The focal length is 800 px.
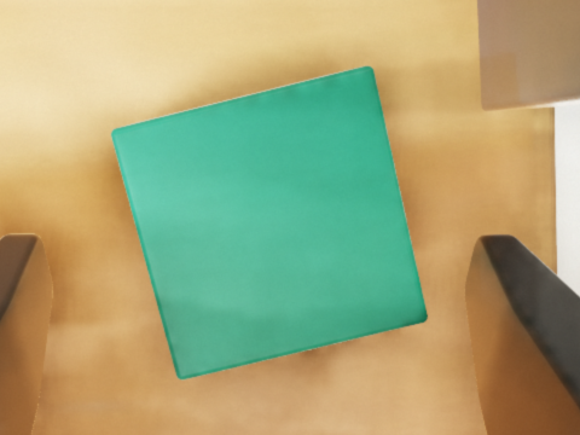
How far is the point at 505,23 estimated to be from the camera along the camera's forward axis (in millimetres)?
103

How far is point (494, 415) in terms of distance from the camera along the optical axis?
0.091 m

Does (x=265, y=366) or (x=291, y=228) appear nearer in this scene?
(x=291, y=228)

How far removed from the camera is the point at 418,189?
0.118 m

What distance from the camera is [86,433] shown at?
0.121 m

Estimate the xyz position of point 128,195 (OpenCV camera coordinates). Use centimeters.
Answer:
(-1.8, -0.2, 8.7)

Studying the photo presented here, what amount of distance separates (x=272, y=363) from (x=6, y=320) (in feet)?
0.160

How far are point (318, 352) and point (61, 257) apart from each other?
41 millimetres

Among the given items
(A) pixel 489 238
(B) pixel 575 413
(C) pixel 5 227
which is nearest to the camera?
(B) pixel 575 413

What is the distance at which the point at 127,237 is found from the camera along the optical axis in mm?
117

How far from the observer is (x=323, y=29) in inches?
4.49

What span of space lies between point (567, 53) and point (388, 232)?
2.6cm

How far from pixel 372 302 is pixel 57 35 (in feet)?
0.194

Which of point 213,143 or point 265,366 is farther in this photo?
point 265,366

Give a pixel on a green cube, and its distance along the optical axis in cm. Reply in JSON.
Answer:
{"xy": [273, 262], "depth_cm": 8.9}

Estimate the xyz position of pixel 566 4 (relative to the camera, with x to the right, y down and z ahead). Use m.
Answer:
(0.028, -0.022, 0.084)

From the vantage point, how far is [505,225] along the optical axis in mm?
120

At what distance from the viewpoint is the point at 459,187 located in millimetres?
119
